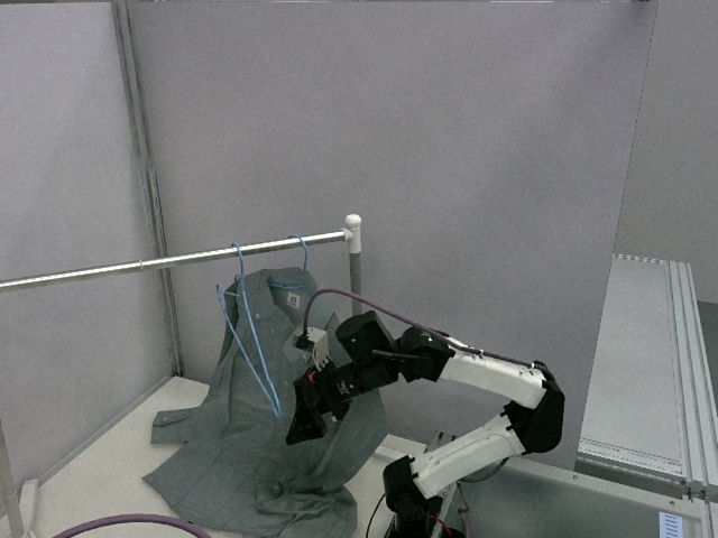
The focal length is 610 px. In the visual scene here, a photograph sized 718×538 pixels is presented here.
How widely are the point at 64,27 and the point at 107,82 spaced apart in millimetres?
143

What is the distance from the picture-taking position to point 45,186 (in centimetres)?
121.4

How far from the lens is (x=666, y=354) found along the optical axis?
5.634ft

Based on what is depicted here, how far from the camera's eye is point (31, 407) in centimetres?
126.8

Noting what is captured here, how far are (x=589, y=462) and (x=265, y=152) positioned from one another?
3.249ft

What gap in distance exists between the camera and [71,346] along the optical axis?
134.0cm

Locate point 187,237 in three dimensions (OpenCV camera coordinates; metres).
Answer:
(-0.420, -0.079, 1.499)

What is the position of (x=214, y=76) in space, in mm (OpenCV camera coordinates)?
(-306, -409, 1296)

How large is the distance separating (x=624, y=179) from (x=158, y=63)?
38.88 inches

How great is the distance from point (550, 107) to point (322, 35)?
449mm

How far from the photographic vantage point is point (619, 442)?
1.385m

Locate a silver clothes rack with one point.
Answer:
(104,272)

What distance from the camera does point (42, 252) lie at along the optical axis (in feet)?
4.040

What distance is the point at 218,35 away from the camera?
1255 mm

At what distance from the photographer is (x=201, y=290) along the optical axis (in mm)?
1551

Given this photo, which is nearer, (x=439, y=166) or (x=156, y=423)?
(x=439, y=166)

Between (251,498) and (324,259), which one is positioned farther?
(324,259)

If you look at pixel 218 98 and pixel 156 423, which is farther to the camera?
pixel 156 423
